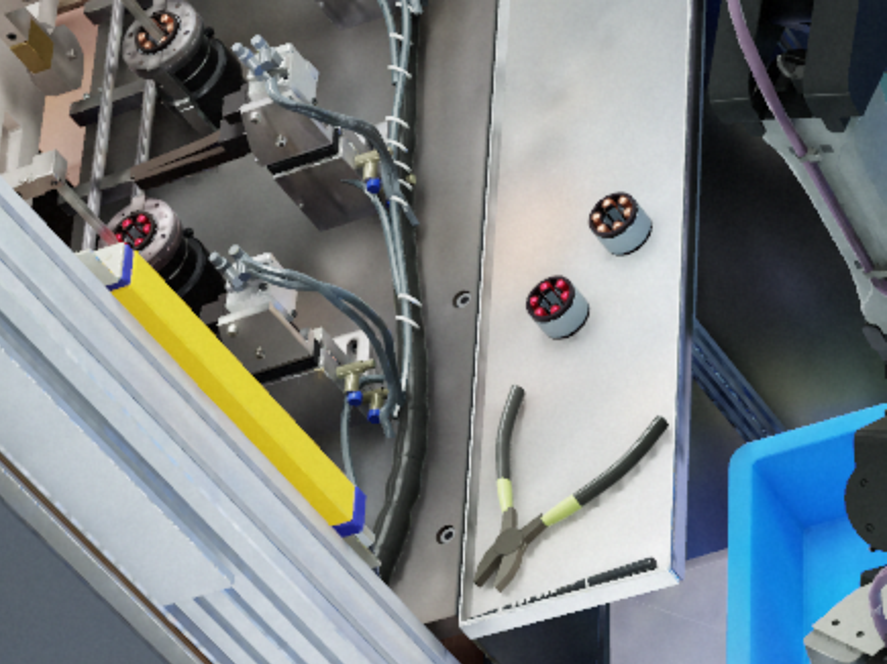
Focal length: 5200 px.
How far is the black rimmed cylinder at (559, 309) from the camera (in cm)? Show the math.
Actual span ≈ 4.3 cm
Edges: (535, 285), (580, 329)
Span in the image = √((580 − 535)² + (329 − 285)²) = 63 px
Depth = focal length × actual span / span in the image = 5200 × 4.3 / 63 = 354.9 cm
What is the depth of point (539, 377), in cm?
339.6
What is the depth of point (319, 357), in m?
3.398
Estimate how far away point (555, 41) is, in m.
3.570
